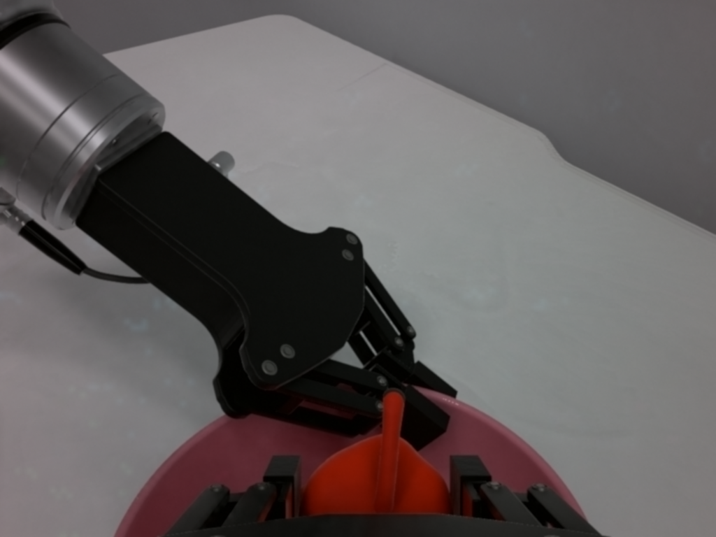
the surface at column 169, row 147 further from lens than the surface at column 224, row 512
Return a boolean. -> true
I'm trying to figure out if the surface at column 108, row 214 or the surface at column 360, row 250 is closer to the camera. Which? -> the surface at column 108, row 214
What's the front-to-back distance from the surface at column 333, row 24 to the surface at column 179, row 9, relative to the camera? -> 12.5 inches
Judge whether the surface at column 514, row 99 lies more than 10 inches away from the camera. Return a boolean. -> true
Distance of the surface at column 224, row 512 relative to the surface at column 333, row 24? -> 26.8 inches
